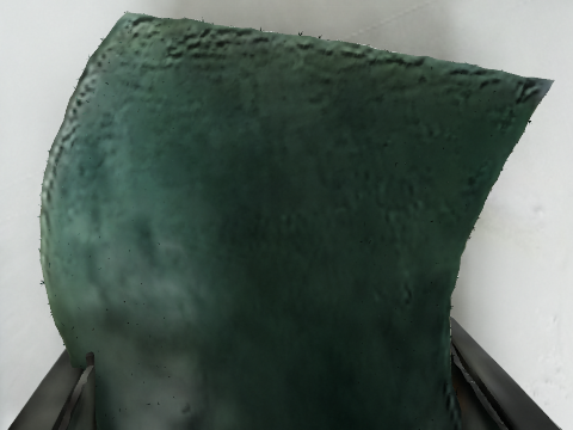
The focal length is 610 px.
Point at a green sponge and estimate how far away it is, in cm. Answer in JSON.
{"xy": [199, 250], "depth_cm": 8.9}
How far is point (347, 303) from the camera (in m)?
0.090
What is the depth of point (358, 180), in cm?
8.8
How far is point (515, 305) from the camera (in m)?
0.141
